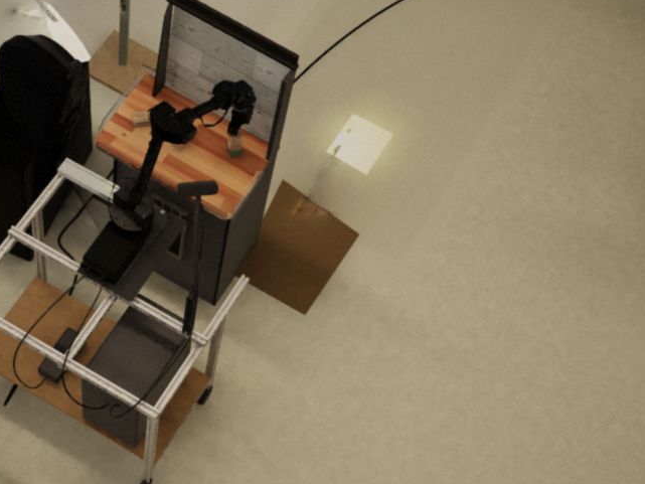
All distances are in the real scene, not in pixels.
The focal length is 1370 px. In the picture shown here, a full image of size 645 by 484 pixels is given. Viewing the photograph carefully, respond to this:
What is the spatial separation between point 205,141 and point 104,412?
0.719 m

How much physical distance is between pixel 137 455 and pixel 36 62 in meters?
1.009

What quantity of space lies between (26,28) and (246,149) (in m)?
0.678

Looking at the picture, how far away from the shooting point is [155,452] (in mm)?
3435

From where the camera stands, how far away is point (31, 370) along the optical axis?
3.487 meters

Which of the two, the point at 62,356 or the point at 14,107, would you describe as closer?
the point at 62,356

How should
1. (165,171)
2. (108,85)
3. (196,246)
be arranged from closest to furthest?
(196,246), (165,171), (108,85)

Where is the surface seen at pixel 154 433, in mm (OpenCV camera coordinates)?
(-390, 443, 3166)

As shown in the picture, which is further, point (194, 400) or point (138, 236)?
point (194, 400)

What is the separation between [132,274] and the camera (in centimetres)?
320.4

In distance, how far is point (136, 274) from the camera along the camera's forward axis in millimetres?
3205

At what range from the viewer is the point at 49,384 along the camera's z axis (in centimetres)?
347.6

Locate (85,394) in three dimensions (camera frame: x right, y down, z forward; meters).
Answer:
(-0.572, 0.368, 3.289)

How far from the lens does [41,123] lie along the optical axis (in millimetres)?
3359

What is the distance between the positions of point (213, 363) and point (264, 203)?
49.0 cm

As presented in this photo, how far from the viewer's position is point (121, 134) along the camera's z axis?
3.419 metres

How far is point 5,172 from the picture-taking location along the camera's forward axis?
3.408 meters

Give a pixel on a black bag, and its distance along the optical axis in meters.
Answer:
(23, 66), 3.394 meters
